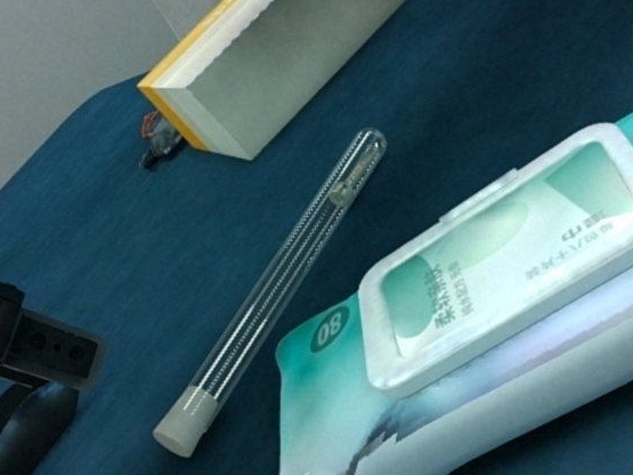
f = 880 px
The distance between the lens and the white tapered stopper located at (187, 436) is 15.3in.
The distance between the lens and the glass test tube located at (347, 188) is 18.3in.
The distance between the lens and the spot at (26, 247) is 34.8in.
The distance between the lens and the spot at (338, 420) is 10.7in.
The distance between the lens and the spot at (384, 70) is 23.1in.
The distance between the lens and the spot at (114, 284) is 24.8in.
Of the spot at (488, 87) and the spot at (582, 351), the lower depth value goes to the spot at (582, 351).
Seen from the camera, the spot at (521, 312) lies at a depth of 9.7in.
